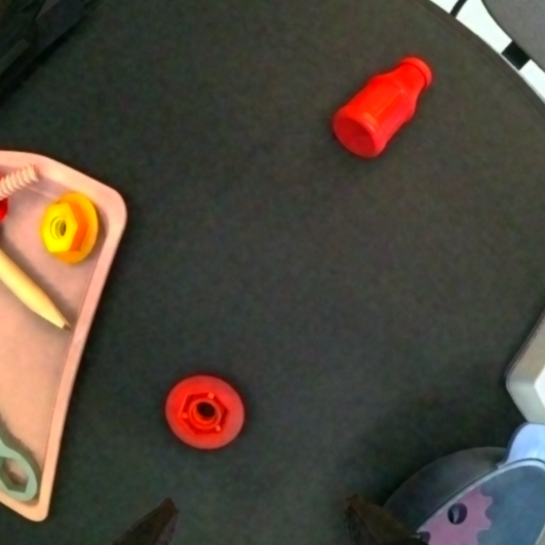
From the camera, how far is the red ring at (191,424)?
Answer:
It's roughly 13.5 cm from the lens.
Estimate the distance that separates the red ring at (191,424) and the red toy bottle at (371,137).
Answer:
Best guess: 16.1 cm.
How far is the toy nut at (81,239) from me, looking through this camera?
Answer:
Close to 13.7 cm.
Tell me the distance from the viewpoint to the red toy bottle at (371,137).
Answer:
About 13.8 cm.
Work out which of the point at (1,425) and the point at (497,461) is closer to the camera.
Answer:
It's the point at (497,461).
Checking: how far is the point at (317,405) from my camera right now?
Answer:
Approximately 14.8 cm.
